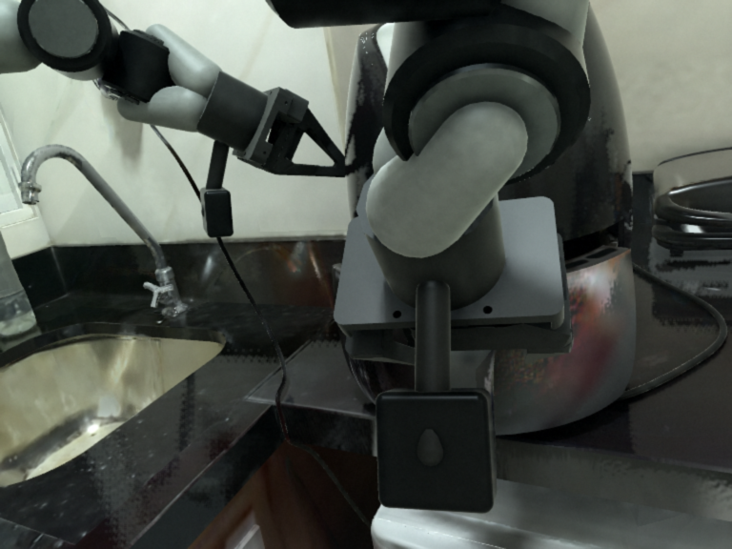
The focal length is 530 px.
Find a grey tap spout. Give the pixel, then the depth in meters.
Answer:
[51,151], 0.661 meters

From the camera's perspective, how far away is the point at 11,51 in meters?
0.400

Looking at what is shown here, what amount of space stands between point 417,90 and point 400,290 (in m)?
0.105

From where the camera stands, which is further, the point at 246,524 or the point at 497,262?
the point at 246,524

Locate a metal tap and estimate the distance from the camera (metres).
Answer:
(171, 299), 0.819 metres

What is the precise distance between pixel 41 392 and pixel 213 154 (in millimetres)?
605

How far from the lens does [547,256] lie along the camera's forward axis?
9.26 inches

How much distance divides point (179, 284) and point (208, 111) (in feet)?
1.632

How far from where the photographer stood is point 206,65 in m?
0.447

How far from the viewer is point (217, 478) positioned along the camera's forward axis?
0.431 meters

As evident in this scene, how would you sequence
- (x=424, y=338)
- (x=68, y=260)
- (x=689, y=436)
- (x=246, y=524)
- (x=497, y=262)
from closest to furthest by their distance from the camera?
1. (x=424, y=338)
2. (x=497, y=262)
3. (x=689, y=436)
4. (x=246, y=524)
5. (x=68, y=260)

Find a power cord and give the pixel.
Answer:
[280, 388]

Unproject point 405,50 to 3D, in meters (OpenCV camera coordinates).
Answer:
(0.011, -0.060, 0.144)

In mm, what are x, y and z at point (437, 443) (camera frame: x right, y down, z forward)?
(26, 60, 191)

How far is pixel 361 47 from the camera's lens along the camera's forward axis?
1.466 feet

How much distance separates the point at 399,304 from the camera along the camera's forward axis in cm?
24.4

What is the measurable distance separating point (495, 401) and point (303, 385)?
21.3cm

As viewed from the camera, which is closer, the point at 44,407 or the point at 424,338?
the point at 424,338

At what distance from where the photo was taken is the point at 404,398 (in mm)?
198

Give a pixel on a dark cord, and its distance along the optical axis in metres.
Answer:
[722, 337], 0.474 metres

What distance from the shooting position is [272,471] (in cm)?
50.8
